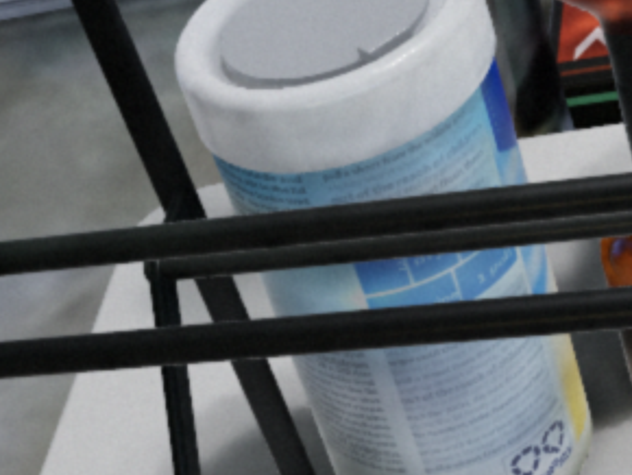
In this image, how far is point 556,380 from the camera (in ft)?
2.091

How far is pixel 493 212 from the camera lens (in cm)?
40.4

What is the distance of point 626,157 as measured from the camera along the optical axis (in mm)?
815

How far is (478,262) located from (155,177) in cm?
11.6

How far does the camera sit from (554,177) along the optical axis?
2.689ft

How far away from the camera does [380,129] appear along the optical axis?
0.540 m

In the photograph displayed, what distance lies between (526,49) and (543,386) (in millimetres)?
259

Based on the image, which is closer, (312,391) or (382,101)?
(382,101)

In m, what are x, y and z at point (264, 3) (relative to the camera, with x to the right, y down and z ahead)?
(-0.018, -0.082, 0.594)

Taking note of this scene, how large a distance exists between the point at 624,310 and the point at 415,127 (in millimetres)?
191

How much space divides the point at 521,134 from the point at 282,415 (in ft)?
0.892

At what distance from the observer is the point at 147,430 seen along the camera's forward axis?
763mm

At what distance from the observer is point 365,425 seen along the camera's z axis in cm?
62.6

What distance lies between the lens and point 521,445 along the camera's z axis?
63.3cm

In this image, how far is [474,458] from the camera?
0.627 meters

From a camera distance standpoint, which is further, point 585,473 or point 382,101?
point 585,473

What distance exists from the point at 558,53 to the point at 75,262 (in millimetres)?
1181

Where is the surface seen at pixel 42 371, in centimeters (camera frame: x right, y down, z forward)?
(-6.7, 3.3, 41.3)

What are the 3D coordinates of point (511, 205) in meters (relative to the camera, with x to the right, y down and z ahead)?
(0.047, -0.008, 0.403)

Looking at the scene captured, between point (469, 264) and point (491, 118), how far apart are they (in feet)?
0.168
